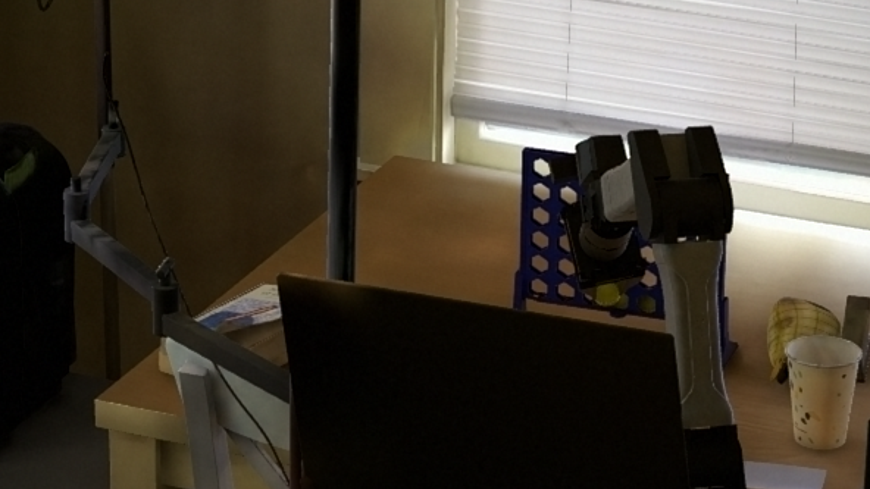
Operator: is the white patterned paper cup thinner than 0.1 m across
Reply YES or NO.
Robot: YES
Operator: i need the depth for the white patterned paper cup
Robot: 3.83 m
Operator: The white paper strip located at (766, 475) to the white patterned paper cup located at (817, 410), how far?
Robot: 0.10 m
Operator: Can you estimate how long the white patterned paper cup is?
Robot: 0.13 m
